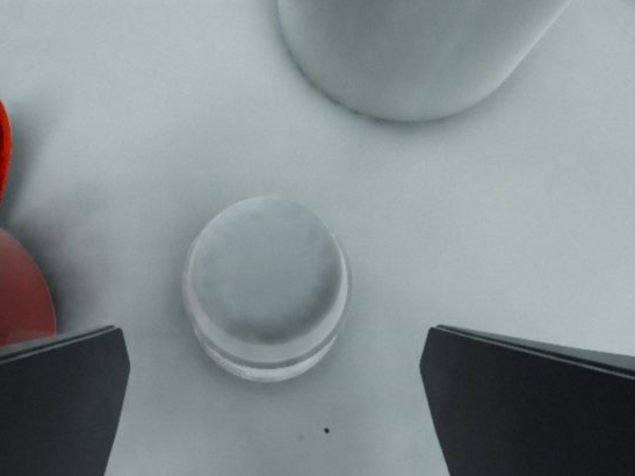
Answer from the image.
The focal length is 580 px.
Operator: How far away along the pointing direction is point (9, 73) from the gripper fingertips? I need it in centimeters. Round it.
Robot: 11
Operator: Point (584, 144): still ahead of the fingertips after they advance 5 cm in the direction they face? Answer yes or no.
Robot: Yes.
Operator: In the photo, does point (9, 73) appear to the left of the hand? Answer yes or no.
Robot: Yes.
